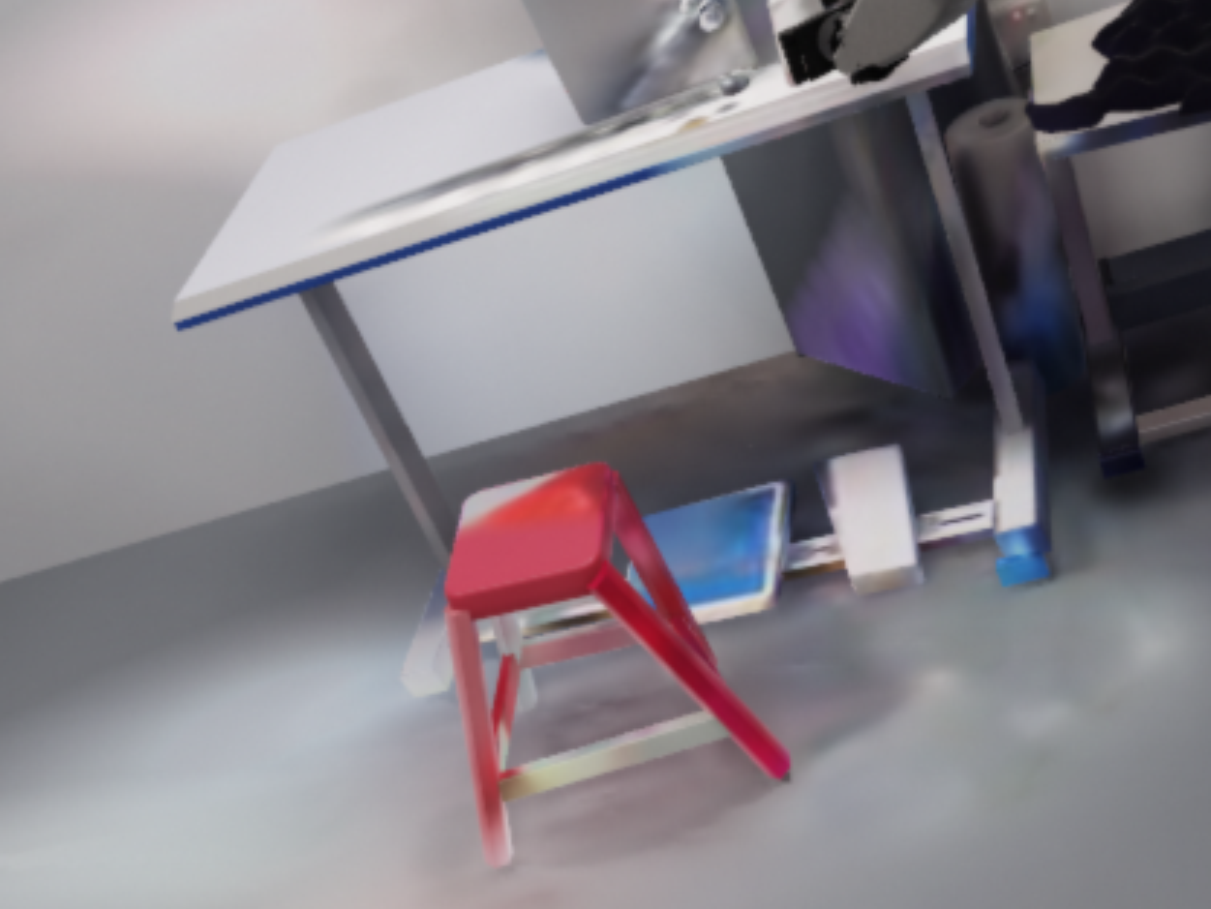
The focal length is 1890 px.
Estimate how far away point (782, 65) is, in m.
2.470
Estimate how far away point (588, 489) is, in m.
2.717
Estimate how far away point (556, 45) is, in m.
2.585
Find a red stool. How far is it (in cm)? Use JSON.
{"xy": [570, 544], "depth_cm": 262.0}
